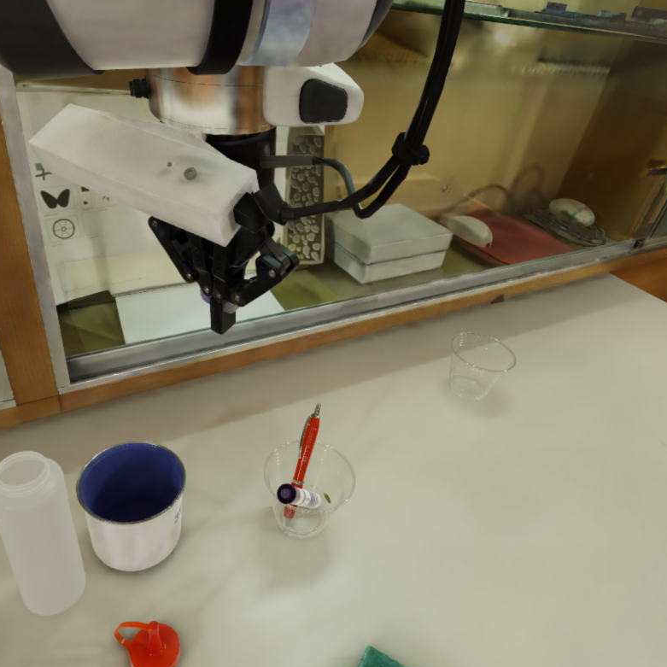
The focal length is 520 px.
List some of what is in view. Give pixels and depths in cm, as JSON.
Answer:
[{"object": "white mug", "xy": [134, 489], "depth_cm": 53.0}, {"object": "orange plastic cap", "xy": [145, 652], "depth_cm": 40.9}, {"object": "red pen", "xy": [311, 426], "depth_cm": 55.1}, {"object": "white plastic bottle", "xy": [60, 579], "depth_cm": 40.9}, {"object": "plastic cup", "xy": [493, 356], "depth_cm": 81.6}]

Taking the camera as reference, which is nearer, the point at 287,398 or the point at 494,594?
the point at 494,594

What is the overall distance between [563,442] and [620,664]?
0.306m

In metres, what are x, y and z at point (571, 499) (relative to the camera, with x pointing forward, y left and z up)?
(0.666, -0.299, -0.211)

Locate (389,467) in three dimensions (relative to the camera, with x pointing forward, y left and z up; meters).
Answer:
(0.653, -0.070, -0.171)

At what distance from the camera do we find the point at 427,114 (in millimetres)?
202

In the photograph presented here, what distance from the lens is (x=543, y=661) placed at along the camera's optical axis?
1.592 feet

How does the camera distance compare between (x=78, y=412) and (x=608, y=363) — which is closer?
(x=78, y=412)

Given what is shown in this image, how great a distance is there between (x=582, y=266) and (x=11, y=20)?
1.015m

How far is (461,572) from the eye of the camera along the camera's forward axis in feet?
1.796

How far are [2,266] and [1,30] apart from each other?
0.310 m

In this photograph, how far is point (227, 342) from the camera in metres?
0.631

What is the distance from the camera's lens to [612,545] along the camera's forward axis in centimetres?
61.6

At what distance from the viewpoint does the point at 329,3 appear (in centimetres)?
19.9

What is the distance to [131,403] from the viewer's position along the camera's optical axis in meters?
0.663

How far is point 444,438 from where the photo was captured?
71.7 cm

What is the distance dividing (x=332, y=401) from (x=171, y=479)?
0.933ft
